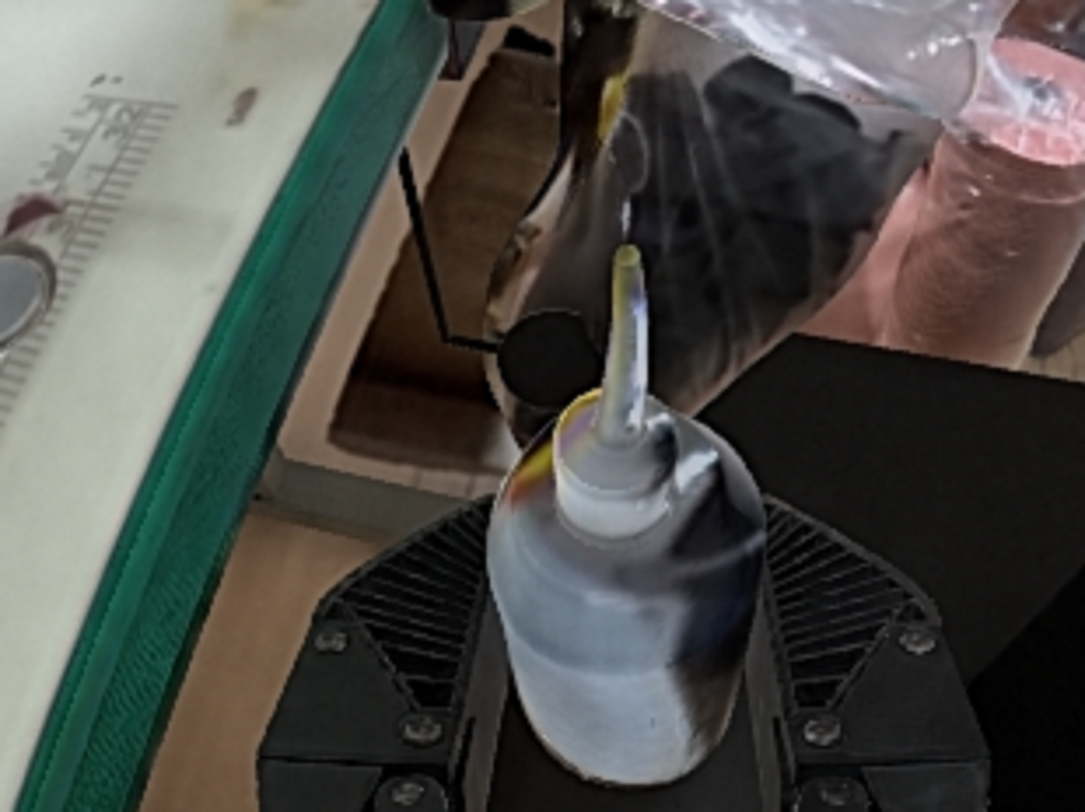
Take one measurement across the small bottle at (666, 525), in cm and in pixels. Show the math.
True span ≈ 3.7 cm
Opposite edges: (501, 490), (766, 547)
Apparent span = sqrt((766 - 501)^2 + (547 - 490)^2) = 271 px
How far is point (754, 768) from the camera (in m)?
0.578
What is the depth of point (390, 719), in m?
0.136
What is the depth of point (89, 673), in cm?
17.0
